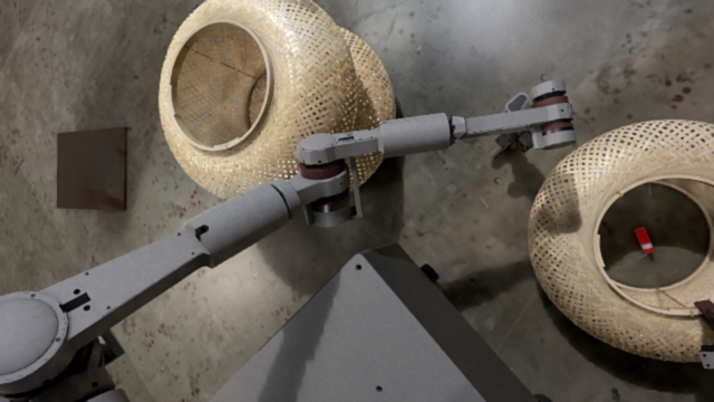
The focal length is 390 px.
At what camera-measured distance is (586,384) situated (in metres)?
0.85

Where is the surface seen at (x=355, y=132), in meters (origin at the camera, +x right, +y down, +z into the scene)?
(-0.002, -0.101, 0.571)

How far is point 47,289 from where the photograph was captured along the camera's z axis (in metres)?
0.39

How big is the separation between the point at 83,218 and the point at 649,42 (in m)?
1.88

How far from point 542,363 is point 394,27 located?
2.956 ft

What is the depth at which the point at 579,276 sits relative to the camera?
2.311 ft

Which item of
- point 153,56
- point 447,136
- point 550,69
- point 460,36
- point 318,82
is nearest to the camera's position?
point 447,136

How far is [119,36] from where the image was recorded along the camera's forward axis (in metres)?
1.45

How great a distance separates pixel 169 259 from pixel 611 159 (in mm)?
723

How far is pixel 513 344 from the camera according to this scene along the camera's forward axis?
35.86 inches

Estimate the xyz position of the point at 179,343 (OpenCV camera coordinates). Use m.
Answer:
(-0.609, 0.487, 1.331)

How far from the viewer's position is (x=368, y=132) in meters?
0.56

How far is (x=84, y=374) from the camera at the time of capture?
39.8cm

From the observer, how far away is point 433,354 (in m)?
0.59

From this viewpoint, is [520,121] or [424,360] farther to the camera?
[424,360]

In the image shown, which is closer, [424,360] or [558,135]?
[558,135]

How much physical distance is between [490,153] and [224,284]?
2.947 feet
